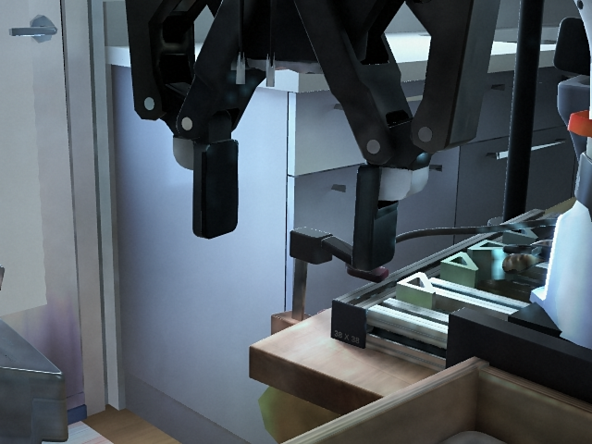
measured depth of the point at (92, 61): 207 centimeters.
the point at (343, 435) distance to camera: 50 centimeters.
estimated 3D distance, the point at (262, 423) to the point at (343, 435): 140 centimeters.
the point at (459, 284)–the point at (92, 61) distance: 143 centimeters.
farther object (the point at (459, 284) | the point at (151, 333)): The point at (151, 333).
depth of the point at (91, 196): 212 centimeters.
